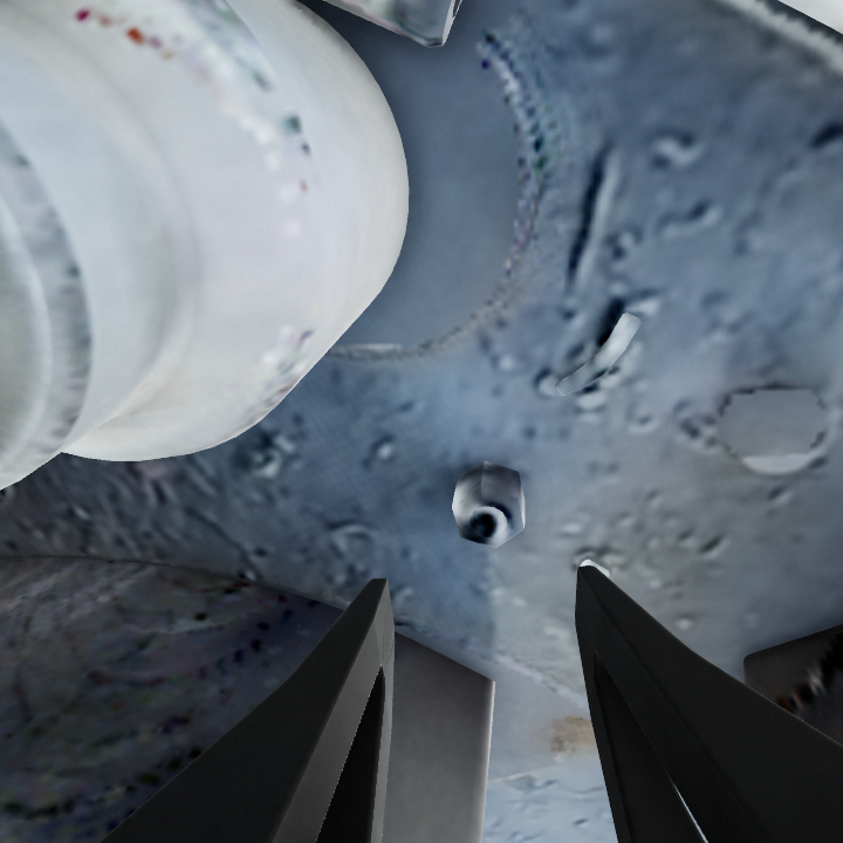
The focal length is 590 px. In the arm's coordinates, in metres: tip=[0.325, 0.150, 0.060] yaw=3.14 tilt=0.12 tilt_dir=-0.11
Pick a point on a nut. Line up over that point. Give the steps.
Nut: at (489, 512)
Going straight down, the gripper lands at: (494, 490)
Gap right in the image ≈ -0.001 m
Gap up in the image ≈ -0.004 m
Image right, in the arm's axes = (cos(yaw), sin(yaw)) = (cos(3.14), sin(3.14)) = (-1.000, 0.002)
Image up, in the arm's axes = (-sin(yaw), cos(yaw)) = (-0.002, -1.000)
Move = gap right × image right + gap up × image up = -0.001 × (-1.000, 0.002) + (-0.004) × (-0.002, -1.000) = (0.001, 0.004) m
Target = tip + move = (0.325, 0.150) + (0.001, 0.004) = (0.326, 0.154) m
Length of the move = √(0.001² + 0.004²) = 0.004 m
Already lined up (within 0.02 m)? 0.004 < 0.02, so yes
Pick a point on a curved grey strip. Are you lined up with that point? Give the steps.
Curved grey strip: at (615, 342)
Going straight down, the gripper lands at: (494, 490)
Gap right in the image ≈ 0.026 m
Gap up in the image ≈ 0.038 m
Image right, in the arm's axes = (cos(yaw), sin(yaw)) = (cos(3.14), sin(3.14)) = (-1.000, 0.002)
Image up, in the arm's axes = (-sin(yaw), cos(yaw)) = (-0.002, -1.000)
Move = gap right × image right + gap up × image up = 0.026 × (-1.000, 0.002) + 0.038 × (-0.002, -1.000) = (-0.026, -0.038) m
Target = tip + move = (0.325, 0.150) + (-0.026, -0.038) = (0.299, 0.112) m
Length of the move = √((-0.026)² + (-0.038)²) = 0.046 m
Lined up (within 0.02 m)? 0.046 ≥ 0.02, so no
